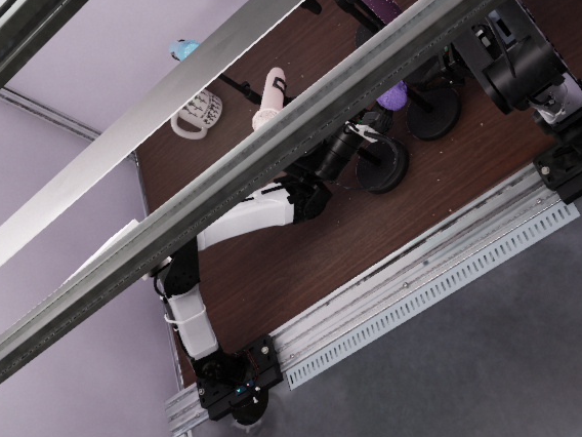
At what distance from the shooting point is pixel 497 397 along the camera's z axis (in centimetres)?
129.3

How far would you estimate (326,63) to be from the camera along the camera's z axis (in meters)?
1.779

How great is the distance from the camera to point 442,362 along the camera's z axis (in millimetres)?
1374

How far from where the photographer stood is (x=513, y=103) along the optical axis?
1.002 m

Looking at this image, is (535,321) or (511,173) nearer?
(535,321)

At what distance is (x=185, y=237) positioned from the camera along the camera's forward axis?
743mm

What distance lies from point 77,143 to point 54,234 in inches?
13.72

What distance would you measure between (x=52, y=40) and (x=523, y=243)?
3.731ft

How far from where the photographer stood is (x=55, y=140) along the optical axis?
199.6 centimetres

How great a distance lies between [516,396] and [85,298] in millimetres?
764

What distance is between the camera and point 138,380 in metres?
1.738

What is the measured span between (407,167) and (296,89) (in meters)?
0.387

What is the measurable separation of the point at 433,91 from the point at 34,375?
0.916 meters

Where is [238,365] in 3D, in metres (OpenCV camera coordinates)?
(-0.103, 0.286, 1.594)

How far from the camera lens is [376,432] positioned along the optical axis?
1.409 meters

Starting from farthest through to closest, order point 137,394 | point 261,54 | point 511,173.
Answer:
1. point 261,54
2. point 137,394
3. point 511,173

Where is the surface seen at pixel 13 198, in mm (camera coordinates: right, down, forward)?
(-596, -43, 1757)

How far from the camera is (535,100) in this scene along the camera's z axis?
3.319ft

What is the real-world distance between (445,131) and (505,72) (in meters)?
0.521

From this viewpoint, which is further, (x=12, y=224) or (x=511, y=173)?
(x=511, y=173)

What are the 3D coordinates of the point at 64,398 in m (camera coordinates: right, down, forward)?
(-0.429, 0.340, 1.546)

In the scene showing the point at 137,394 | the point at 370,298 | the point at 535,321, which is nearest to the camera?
the point at 535,321

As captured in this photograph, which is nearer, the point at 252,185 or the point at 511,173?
the point at 252,185
